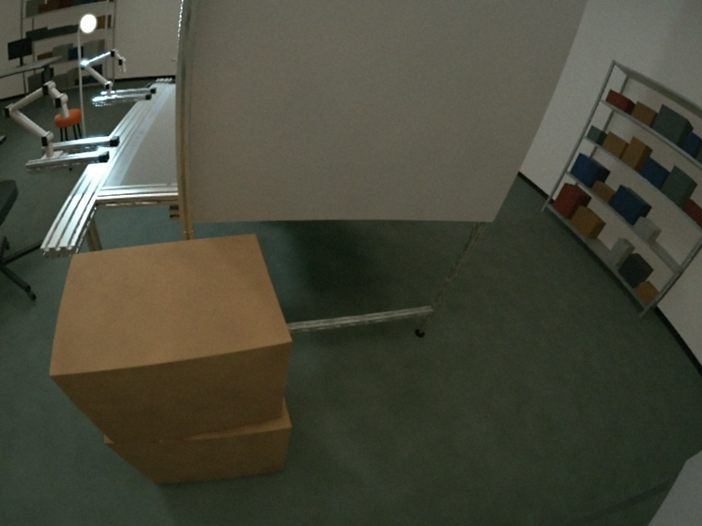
distance from camera to point x=364, y=517 (inches): 35.7
real distance the cardboard boxes at x=135, y=362 to point x=326, y=357 (inches): 40.9
more distant of point x=206, y=466 / the cardboard boxes at x=135, y=362: point x=206, y=466
point x=277, y=100 depth (inches): 25.3
nearer to lens (point x=326, y=357 / point x=385, y=490): point x=385, y=490
